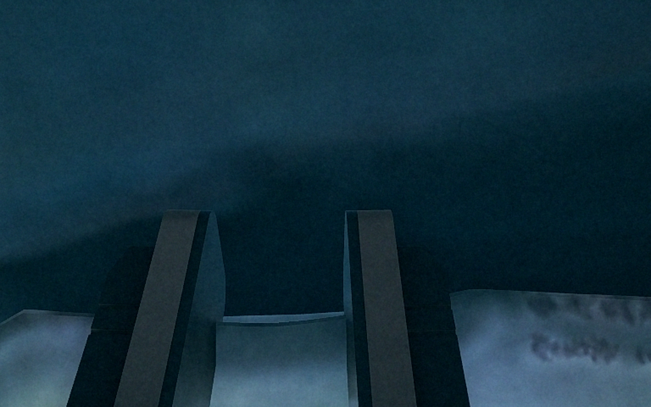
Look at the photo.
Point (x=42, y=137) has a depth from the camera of 115 millimeters.
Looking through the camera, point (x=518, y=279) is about 143 millimeters away.
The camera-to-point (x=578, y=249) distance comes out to 136 millimeters.
